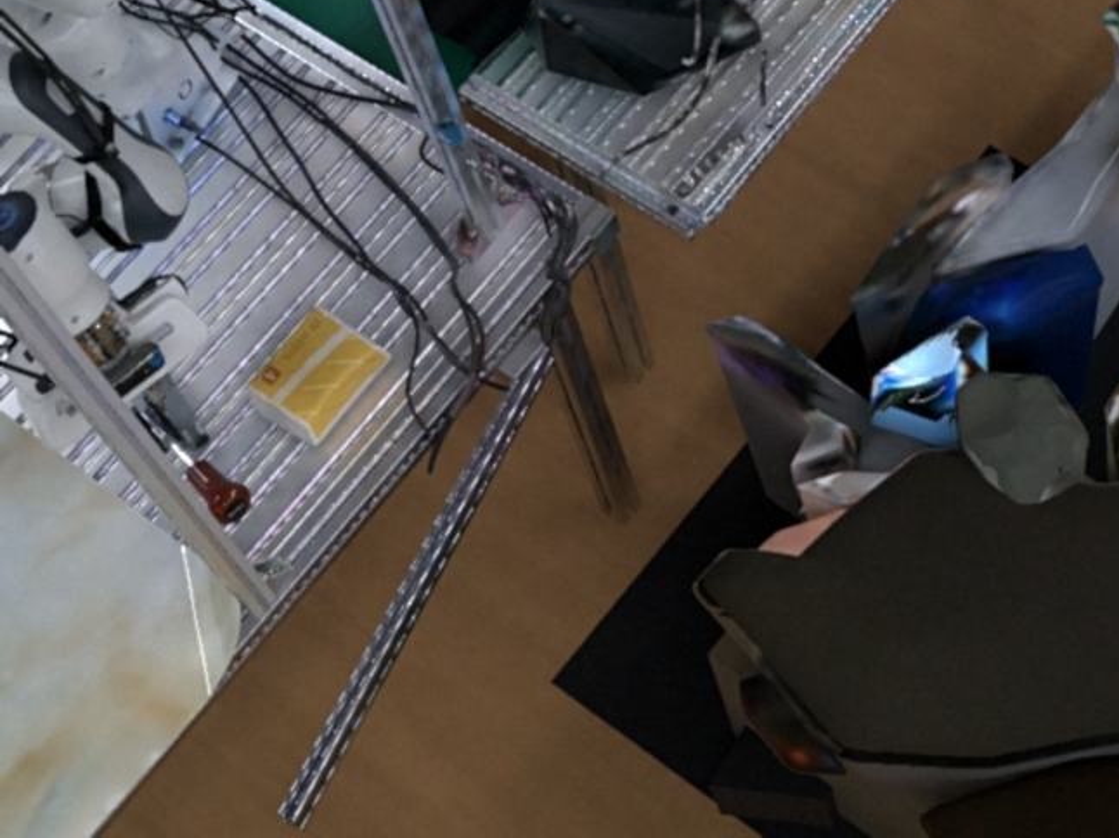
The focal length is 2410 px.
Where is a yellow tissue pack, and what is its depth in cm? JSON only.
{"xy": [321, 380], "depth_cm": 250.3}
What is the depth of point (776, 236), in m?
3.44
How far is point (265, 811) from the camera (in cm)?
313.2
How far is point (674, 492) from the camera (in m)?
3.27
